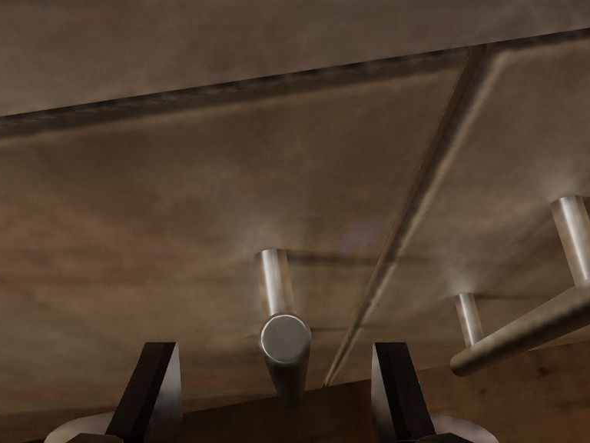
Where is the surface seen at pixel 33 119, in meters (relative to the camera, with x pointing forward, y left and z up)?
(0.099, 0.040, 0.016)

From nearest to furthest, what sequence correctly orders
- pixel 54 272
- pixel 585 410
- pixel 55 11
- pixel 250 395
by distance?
pixel 55 11 → pixel 54 272 → pixel 250 395 → pixel 585 410

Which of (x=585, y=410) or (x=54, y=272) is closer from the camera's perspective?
(x=54, y=272)

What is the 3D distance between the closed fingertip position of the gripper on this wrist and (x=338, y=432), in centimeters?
68.2

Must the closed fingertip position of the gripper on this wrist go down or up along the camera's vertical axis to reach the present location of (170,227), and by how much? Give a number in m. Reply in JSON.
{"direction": "up", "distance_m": 0.035}

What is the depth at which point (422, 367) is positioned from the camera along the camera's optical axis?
2.237ft

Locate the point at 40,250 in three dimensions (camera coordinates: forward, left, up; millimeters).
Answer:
(153, 60, -7)

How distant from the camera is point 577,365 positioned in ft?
2.681

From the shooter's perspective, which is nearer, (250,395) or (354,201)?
(354,201)

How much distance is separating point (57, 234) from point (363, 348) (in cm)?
33.1

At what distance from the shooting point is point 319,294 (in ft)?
0.830

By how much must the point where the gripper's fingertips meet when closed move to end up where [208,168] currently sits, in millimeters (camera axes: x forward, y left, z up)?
(-26, 13, 46)

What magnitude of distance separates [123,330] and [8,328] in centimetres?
4.6

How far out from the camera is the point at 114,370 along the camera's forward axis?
0.340m

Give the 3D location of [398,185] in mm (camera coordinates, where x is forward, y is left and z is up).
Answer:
(153, -25, 9)

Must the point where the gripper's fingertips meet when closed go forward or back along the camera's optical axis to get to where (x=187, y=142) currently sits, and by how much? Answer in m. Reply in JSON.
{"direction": "back", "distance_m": 0.037}

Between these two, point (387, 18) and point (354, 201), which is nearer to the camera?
point (387, 18)

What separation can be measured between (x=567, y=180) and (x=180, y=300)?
0.129 m

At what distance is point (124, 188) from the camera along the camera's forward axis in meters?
0.128

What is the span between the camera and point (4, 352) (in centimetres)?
25.2

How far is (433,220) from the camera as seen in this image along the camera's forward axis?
19.0 cm

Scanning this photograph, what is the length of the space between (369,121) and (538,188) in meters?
0.080

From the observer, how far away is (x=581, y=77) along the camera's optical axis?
4.73 inches

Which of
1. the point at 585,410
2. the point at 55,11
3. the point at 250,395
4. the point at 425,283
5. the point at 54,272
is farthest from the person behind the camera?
the point at 585,410

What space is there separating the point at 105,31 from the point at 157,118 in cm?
2.3

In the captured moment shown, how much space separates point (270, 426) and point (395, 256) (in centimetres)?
62.6

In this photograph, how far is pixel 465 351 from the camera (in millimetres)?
313
